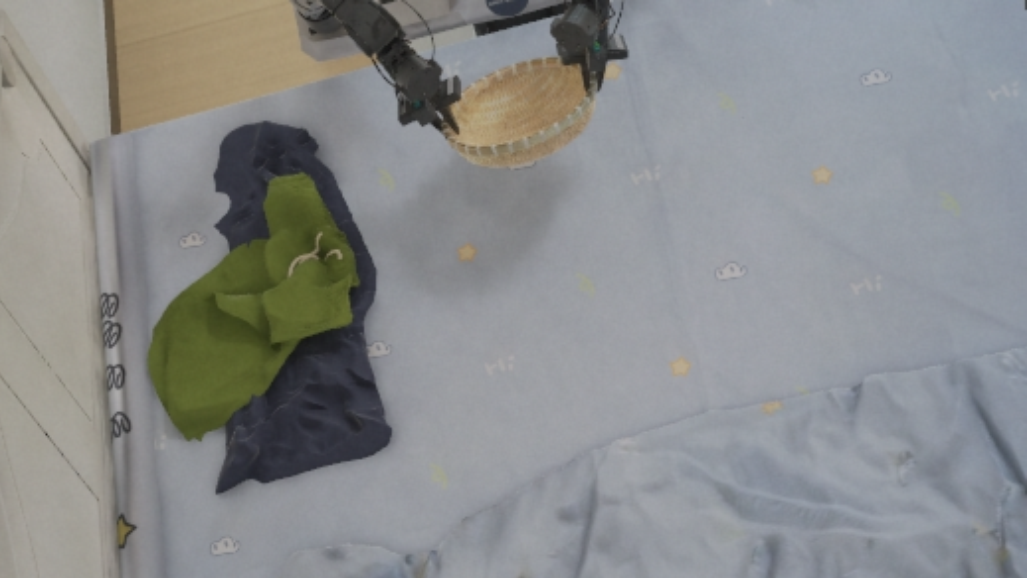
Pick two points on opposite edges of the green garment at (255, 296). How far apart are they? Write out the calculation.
Physical size ≈ 41.5 cm
Edges: (152, 380), (338, 229)
Size in pixels = √((338 − 152)² + (380 − 229)²) = 240 px
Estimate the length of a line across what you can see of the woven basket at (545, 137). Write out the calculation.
Physical size ≈ 26.5 cm
Edges: (447, 141), (597, 84)
Size in pixels = √((597 − 447)² + (141 − 84)²) = 160 px
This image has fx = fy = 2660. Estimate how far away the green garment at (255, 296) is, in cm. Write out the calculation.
Distance = focal length × physical size ÷ size in pixels = 2660 × 41.5 ÷ 240 = 460.0 cm
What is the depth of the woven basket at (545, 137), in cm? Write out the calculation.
Distance = focal length × physical size ÷ size in pixels = 2660 × 26.5 ÷ 160 = 440.6 cm
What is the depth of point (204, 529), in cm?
445.1
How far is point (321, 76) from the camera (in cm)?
545.7
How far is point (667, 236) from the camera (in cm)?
449.7
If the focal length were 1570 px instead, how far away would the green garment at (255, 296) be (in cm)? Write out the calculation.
Distance = focal length × physical size ÷ size in pixels = 1570 × 41.5 ÷ 240 = 271.5 cm
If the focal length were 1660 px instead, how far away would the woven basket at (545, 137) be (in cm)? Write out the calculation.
Distance = focal length × physical size ÷ size in pixels = 1660 × 26.5 ÷ 160 = 274.9 cm
